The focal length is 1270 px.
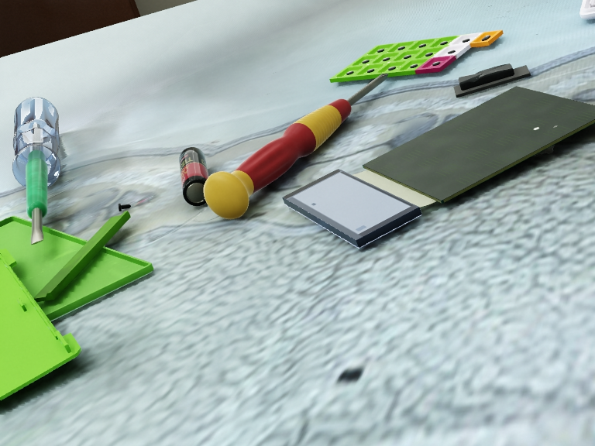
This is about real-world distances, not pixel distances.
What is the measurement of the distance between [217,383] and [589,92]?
183 mm

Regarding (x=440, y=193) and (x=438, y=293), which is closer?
(x=438, y=293)

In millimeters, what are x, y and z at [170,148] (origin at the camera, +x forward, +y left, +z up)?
(535, 53, 32)

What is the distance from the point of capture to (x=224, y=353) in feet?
1.12

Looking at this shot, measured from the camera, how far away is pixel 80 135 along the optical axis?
23.79 inches

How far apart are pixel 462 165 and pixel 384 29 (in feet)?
0.71

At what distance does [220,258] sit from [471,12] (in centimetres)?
23.0

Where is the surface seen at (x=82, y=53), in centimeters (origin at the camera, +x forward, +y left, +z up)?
(79.0, 13.4, 10.5)

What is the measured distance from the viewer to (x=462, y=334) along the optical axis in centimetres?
30.7

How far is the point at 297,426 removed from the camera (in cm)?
29.3

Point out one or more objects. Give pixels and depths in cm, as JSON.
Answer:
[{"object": "green strip", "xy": [70, 270], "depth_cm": 41.8}, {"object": "black red battery", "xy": [196, 160], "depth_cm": 47.2}, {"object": "green perforated rectangle", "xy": [396, 61], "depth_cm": 53.1}, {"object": "dark green circuit board", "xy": [457, 159], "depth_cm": 40.4}, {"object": "clear blue green screwdriver", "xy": [42, 141], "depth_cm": 54.5}]

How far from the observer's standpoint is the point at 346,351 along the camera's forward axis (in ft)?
1.04

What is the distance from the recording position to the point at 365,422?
285 millimetres

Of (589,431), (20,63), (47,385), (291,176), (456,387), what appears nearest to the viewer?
(589,431)

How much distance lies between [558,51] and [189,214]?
156 millimetres

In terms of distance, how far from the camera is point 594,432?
9.98 inches

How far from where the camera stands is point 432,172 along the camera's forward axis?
1.317 feet

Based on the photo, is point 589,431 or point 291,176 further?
point 291,176
